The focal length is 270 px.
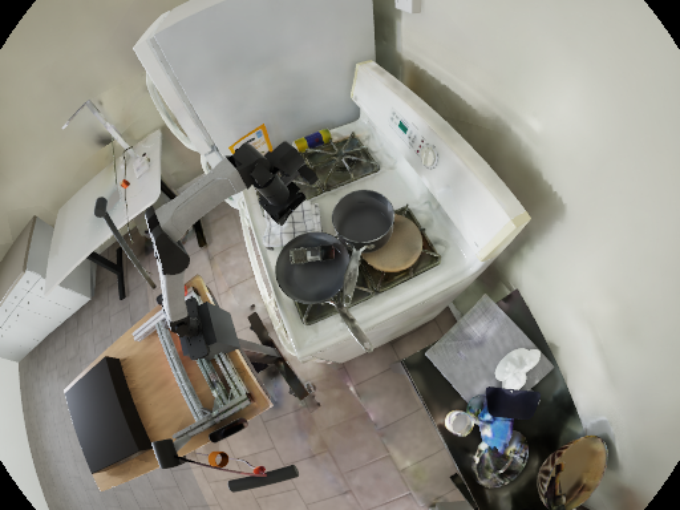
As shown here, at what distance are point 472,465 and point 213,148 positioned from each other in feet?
4.79

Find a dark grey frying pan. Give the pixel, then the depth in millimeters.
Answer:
[308,275], 754 millimeters

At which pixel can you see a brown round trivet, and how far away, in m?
[404,249], 0.745 m

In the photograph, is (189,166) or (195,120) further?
(189,166)

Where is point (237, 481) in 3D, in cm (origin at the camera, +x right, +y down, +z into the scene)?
(-18.4, 40.6, 34.7)

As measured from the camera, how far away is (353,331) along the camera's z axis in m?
0.61

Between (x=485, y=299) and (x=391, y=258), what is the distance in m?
0.41

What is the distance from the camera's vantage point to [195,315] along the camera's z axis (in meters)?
0.77

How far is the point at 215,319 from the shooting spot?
80.9 centimetres

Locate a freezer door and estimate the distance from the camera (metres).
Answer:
[173,92], 0.641 metres

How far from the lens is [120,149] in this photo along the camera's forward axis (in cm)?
153.2

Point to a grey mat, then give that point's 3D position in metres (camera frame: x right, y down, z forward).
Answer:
(494, 331), at (0.528, 0.260, 0.806)

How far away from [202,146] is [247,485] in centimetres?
102.4

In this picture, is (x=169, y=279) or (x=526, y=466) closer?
(x=169, y=279)

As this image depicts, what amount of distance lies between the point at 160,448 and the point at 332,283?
586 mm

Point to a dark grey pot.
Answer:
[364,229]

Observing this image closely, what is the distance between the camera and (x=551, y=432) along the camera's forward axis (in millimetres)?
622

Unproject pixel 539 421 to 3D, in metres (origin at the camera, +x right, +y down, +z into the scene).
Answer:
(0.702, 0.585, 0.651)

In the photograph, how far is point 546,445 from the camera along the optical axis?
0.60 metres

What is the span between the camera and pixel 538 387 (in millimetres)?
705

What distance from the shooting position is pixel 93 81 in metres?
1.01

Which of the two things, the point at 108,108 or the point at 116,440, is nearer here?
the point at 116,440
